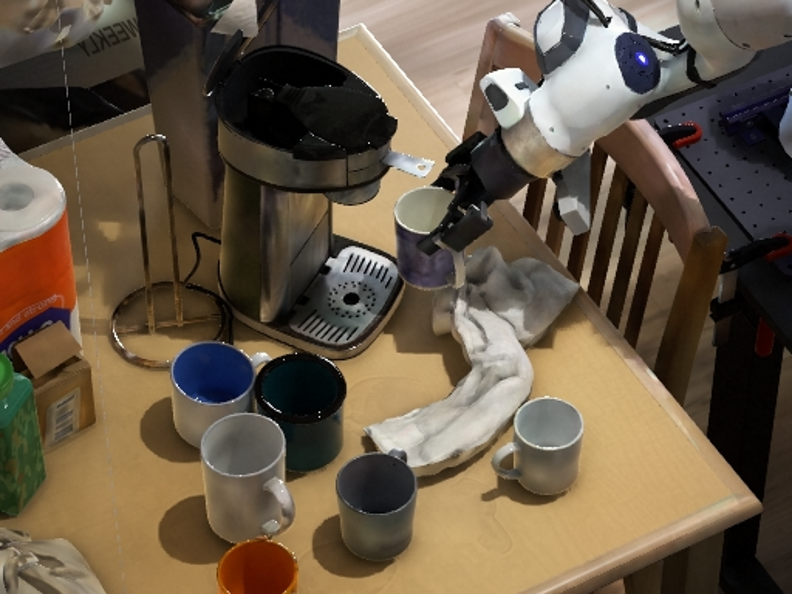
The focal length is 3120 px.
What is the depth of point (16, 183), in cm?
338.8
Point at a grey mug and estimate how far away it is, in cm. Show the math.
Location: (375, 515)
Opposite edges: (371, 453), (386, 559)
Size in the image = √((386 − 371)² + (559 − 453)²) = 107 px
Real size ≈ 11.7 cm
Distance from the camera = focal length × real size / size in the image = 3120 × 11.7 / 107 = 341.2 cm
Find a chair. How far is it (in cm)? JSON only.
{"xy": [664, 184], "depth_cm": 367.8}
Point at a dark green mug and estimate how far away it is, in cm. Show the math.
Location: (308, 430)
Opposite edges: (300, 352), (300, 471)
Size in the image = 471 − 352 = 119 px
Real size ≈ 13.3 cm
Distance from the camera = focal length × real size / size in the image = 3120 × 13.3 / 119 = 348.7 cm
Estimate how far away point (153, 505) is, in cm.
346.3
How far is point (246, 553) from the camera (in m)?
3.320
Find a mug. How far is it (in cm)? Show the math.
Location: (539, 457)
Opposite edges: (524, 487), (567, 402)
Size in the image = √((567 − 524)² + (487 − 402)²) = 95 px
Real size ≈ 10.6 cm
Distance from the camera = focal length × real size / size in the image = 3120 × 10.6 / 95 = 348.1 cm
